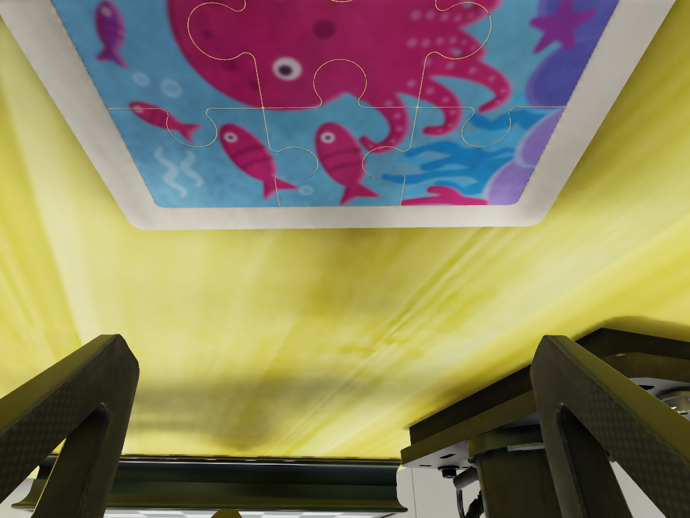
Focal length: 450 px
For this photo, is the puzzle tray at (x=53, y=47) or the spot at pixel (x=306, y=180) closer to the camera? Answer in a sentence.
Comparing the puzzle tray at (x=53, y=47) and the spot at pixel (x=306, y=180), the smaller distance from the camera belongs to the puzzle tray at (x=53, y=47).
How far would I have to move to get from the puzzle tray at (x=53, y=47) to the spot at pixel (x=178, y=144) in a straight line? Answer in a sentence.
The distance of the puzzle tray at (x=53, y=47) from the spot at pixel (x=178, y=144) is about 0.027 m.
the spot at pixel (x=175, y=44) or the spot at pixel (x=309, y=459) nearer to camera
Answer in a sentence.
Between the spot at pixel (x=175, y=44) and the spot at pixel (x=309, y=459), the one that comes first in depth is the spot at pixel (x=175, y=44).
